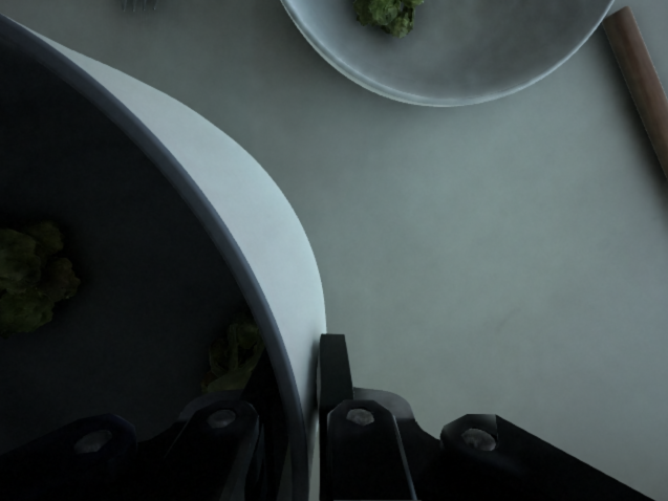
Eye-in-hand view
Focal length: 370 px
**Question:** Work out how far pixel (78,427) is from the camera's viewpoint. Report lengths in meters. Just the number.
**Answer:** 0.06

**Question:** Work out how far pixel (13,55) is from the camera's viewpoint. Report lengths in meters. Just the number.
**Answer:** 0.11

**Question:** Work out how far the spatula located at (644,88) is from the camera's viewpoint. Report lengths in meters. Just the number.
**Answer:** 0.23

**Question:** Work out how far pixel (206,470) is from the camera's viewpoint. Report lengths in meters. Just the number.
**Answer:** 0.05

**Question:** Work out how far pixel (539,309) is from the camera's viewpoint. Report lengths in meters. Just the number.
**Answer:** 0.25

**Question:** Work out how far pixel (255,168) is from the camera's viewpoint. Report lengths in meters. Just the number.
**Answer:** 0.12

